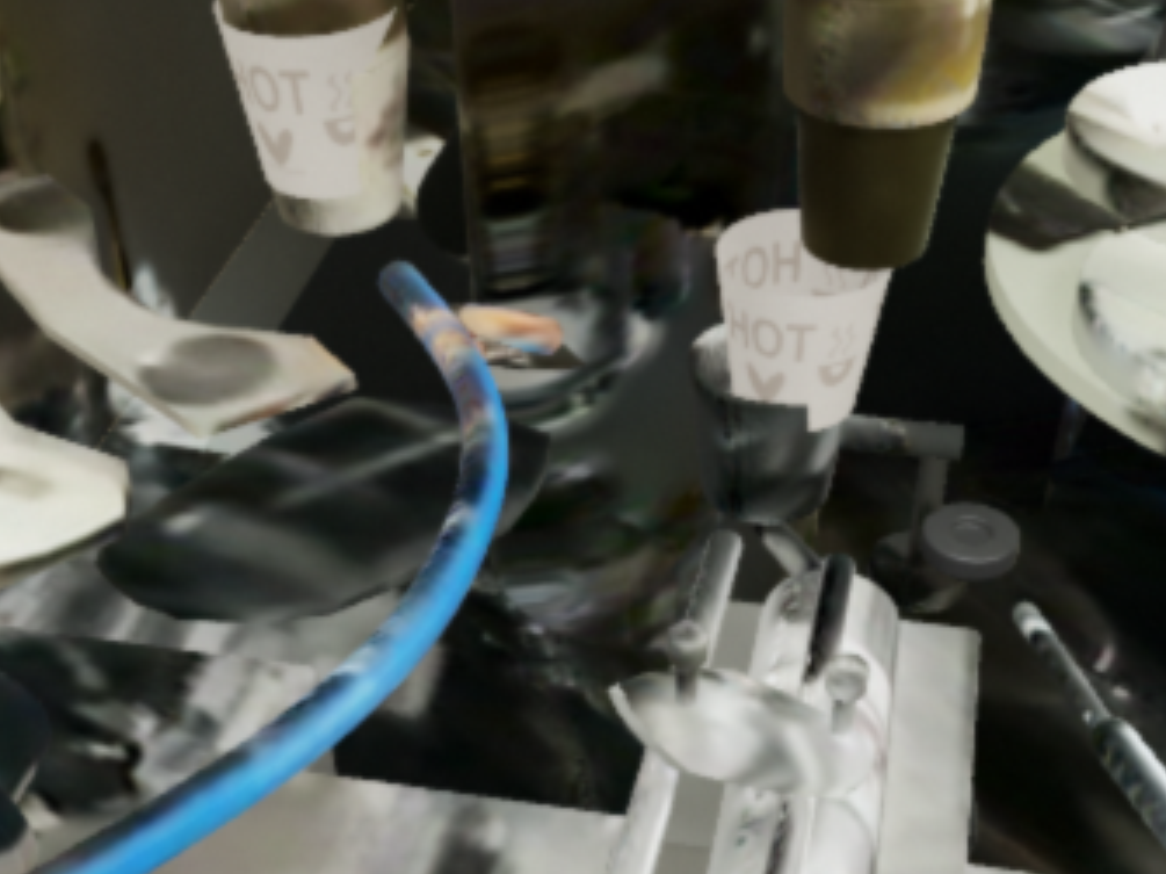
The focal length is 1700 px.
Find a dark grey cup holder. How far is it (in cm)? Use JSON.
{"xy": [753, 475], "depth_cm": 48.0}
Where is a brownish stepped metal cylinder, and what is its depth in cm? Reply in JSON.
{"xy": [875, 43], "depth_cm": 38.0}
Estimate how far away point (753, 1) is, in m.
0.514
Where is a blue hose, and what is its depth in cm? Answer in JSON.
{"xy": [405, 645], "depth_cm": 30.8}
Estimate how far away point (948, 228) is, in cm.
68.9
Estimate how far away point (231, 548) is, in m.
0.462
